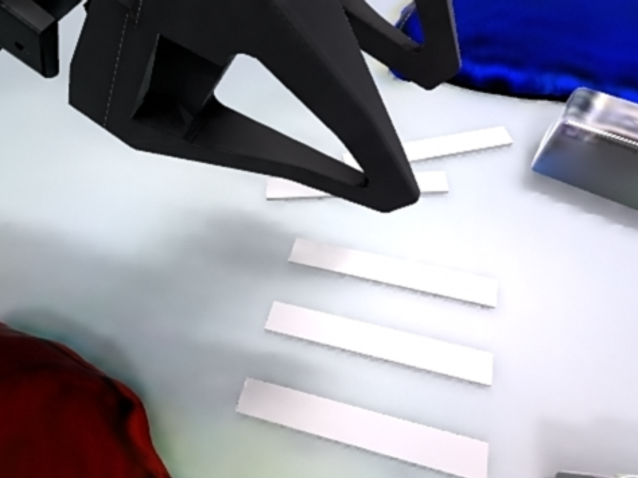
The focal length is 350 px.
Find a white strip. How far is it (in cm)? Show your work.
Pixel: (261, 395)
Endpoints: (240, 393), (487, 463)
Size in the image = √((487 - 240)² + (463 - 393)²) = 257 px
True size ≈ 11.2 cm
Distance = focal length × true size / size in the image = 350 × 11.2 / 257 = 15.3 cm
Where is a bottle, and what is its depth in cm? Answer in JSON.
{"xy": [600, 155], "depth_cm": 19.2}
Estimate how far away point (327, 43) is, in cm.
6.1
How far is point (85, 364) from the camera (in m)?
0.166
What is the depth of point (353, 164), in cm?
22.4
